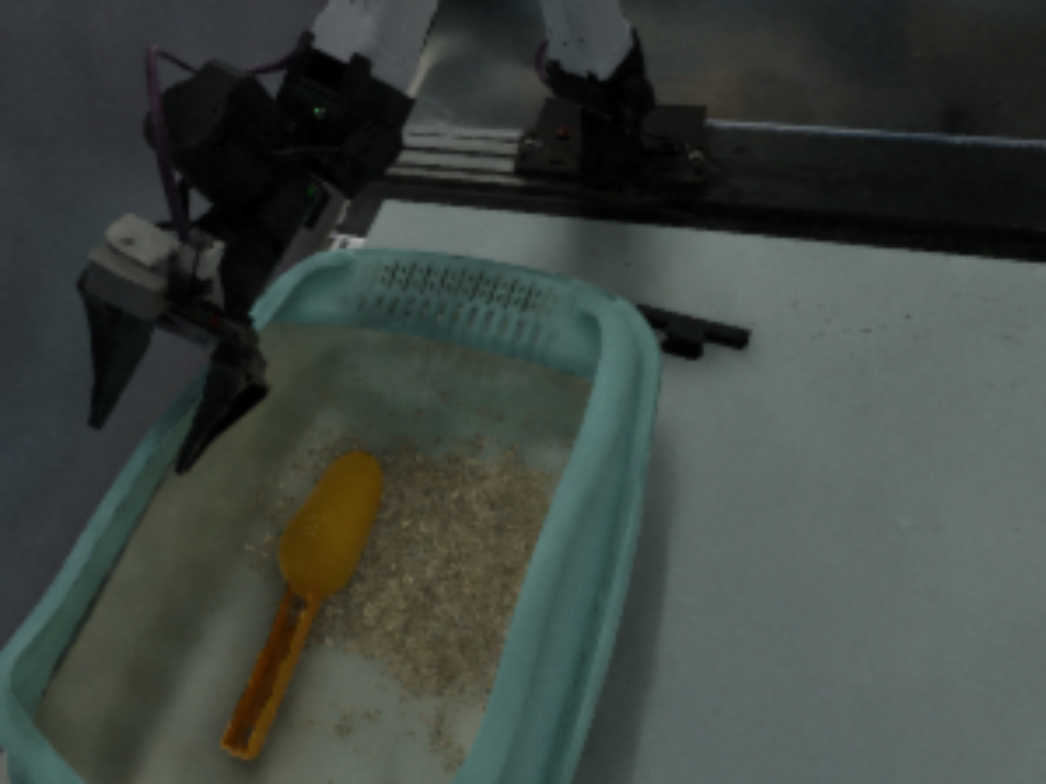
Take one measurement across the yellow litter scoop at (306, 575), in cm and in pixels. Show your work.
Real size ~ 22.6 cm
Edges: (220, 748), (367, 455)
Size in pixels = sqrt((367 - 220)**2 + (748 - 455)**2) = 328 px
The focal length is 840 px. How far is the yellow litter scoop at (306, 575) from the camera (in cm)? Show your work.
Distance = focal length * real size / size in pixels = 840 * 22.6 / 328 = 57.9 cm
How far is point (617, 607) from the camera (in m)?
0.501
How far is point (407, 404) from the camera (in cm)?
72.4
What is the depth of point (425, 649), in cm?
58.4
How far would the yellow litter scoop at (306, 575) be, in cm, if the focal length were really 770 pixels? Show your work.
Distance = focal length * real size / size in pixels = 770 * 22.6 / 328 = 53.1 cm
